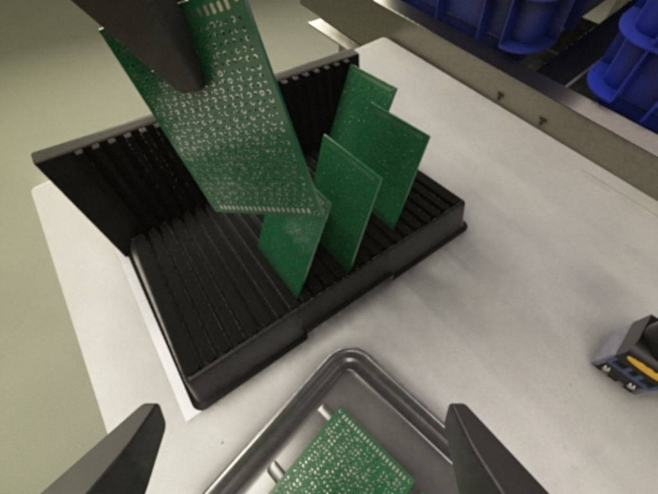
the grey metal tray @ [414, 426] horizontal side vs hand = right
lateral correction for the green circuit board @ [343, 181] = right
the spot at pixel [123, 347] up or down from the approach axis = down
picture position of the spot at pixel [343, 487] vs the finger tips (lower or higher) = lower
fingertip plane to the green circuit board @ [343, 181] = 15 centimeters
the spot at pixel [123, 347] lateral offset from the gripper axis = left: 15 centimeters
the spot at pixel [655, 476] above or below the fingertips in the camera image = below
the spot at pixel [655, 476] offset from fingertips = right: 20 centimeters / down: 13 centimeters / forward: 5 centimeters
